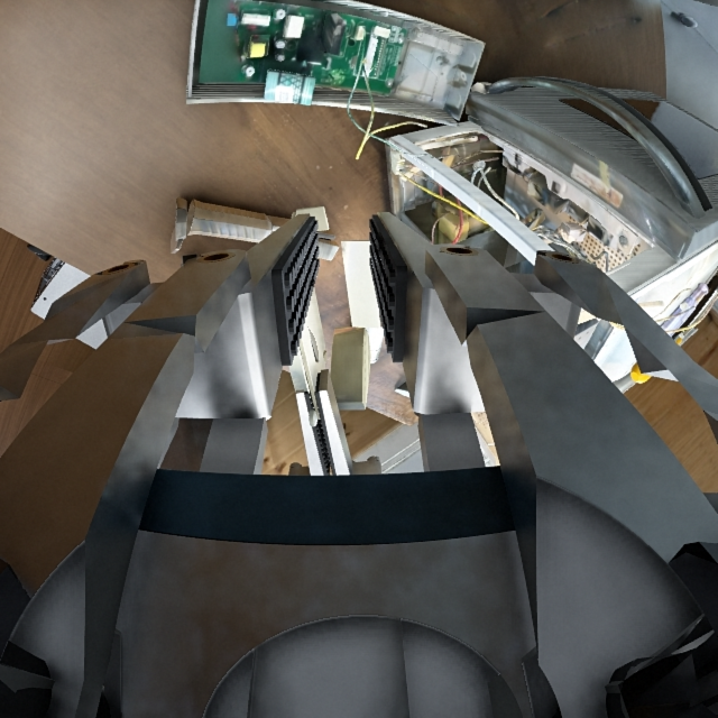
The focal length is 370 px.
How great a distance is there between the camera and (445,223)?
36.6 centimetres

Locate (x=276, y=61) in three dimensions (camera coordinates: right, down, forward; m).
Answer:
(-0.067, -0.244, 0.231)

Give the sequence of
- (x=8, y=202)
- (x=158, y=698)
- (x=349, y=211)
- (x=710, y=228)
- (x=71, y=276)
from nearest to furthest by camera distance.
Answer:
(x=158, y=698) < (x=710, y=228) < (x=8, y=202) < (x=349, y=211) < (x=71, y=276)

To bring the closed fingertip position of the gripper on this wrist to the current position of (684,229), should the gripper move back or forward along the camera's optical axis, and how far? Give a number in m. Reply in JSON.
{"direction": "forward", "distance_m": 0.039}

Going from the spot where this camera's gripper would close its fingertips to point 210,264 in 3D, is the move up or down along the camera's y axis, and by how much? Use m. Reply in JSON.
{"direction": "down", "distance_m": 0.029}

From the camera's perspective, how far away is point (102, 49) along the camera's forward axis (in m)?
0.171

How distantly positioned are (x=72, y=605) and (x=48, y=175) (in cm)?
38.3

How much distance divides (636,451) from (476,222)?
39.6 centimetres

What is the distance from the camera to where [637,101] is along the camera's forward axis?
1.024 ft

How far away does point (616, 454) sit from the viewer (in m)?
0.016

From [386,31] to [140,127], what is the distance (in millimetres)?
230

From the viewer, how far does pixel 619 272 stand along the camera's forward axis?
0.191 meters

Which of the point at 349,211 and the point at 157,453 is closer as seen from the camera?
the point at 157,453

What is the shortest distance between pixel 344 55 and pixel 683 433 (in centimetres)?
104.0

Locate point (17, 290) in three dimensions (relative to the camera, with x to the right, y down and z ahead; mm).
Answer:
(-1158, -234, 868)

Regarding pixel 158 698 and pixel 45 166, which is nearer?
pixel 158 698

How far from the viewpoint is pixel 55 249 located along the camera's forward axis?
276mm

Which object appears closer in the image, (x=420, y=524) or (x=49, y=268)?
(x=420, y=524)

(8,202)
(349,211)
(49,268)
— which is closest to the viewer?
(8,202)

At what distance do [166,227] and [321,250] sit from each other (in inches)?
6.68

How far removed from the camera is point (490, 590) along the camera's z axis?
0.015 metres

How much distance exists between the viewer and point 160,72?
0.212 meters

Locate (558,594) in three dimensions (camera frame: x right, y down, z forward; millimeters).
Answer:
(9, 11, 13)

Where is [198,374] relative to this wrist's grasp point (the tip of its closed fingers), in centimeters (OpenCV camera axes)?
(-2.1, 4.5, -7.4)

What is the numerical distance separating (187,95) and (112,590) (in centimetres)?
32.4

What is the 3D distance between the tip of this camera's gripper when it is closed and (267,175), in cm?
26.2

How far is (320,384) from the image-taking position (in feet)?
0.663
